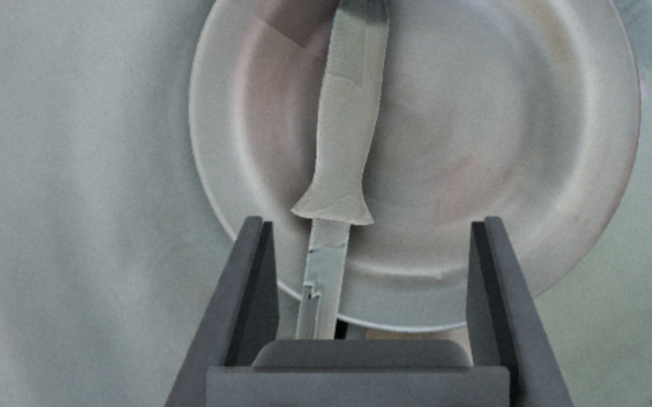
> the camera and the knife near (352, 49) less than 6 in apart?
No.
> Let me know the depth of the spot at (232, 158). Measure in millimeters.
Approx. 372 mm.
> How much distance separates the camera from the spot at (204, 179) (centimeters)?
Approx. 37.0 cm.
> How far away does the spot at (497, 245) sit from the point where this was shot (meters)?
Approx. 0.164 m.
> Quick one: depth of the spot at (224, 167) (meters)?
Approx. 0.371 m.
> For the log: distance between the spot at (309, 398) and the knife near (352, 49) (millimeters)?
Approx. 313 mm.
